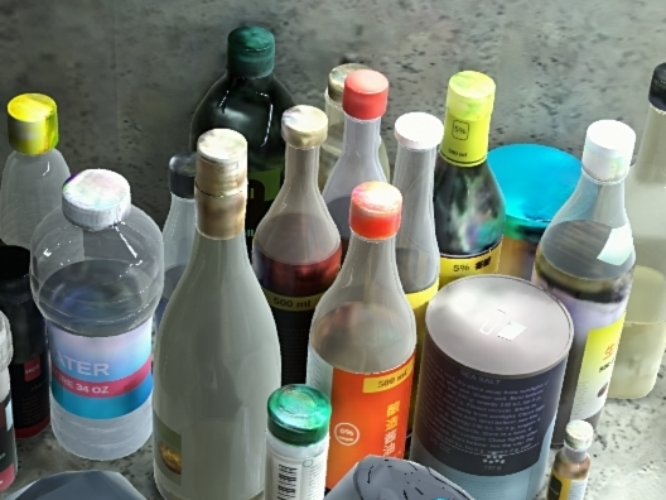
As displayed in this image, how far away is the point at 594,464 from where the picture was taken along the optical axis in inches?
47.81

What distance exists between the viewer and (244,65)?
118.7cm

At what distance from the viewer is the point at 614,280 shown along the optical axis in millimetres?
1130

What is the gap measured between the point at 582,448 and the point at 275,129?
30.8 centimetres

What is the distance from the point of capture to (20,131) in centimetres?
115.8

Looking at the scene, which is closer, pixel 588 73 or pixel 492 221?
pixel 492 221

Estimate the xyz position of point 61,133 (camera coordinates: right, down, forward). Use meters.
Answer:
(-0.203, -0.087, 1.281)

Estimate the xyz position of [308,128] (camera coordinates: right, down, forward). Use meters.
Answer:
(-0.015, -0.077, 1.082)

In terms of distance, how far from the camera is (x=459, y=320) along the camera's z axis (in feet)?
3.681

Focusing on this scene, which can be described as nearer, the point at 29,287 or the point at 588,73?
the point at 29,287

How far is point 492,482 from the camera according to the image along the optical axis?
3.767ft

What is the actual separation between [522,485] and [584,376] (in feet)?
0.286

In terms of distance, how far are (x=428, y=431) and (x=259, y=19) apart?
31.1cm

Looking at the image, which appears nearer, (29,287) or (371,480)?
(371,480)

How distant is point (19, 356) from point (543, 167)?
1.291 feet

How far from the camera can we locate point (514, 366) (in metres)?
1.091

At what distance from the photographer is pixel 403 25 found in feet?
3.951
